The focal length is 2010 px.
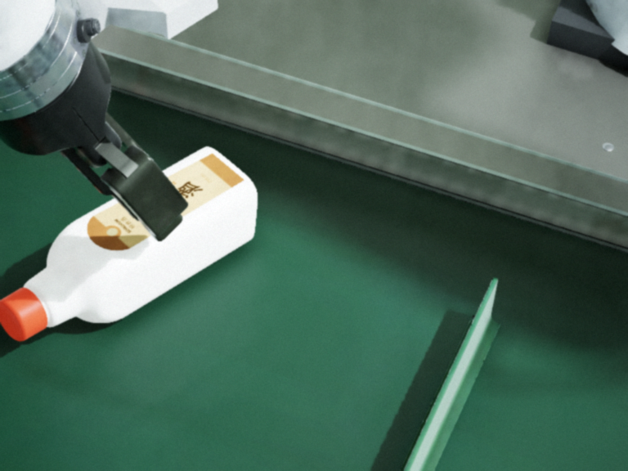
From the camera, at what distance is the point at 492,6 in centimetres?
150.9

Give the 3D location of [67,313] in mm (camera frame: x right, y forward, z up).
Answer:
(-152, 1234, -48)

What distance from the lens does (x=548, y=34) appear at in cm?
149.2

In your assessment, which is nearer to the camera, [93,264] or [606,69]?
[93,264]

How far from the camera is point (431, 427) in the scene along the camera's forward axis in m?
1.192

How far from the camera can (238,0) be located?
4.876ft

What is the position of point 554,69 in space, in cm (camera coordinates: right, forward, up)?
(17.6, 146.4, 12.1)

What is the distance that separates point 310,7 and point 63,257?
0.346m

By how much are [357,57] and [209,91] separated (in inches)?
4.79

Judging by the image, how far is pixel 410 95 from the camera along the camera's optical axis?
4.689ft

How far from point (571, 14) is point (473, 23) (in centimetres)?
7.3

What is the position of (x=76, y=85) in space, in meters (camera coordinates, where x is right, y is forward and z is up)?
(-0.129, 1.092, 0.082)

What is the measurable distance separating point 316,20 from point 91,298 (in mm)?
344

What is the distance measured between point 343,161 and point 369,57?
0.102m

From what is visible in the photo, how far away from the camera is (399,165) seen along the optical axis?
1.381 m

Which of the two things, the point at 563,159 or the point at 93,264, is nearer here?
the point at 93,264

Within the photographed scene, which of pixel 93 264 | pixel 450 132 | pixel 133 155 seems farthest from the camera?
pixel 450 132

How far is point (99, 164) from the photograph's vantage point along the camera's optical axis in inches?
45.01

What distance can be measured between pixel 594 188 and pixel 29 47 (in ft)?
1.539

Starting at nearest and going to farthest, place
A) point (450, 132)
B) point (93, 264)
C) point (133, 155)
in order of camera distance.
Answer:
point (133, 155) < point (93, 264) < point (450, 132)

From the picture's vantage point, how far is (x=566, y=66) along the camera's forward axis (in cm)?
146.8

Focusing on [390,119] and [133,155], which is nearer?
[133,155]

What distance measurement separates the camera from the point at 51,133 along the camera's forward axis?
3.633 ft
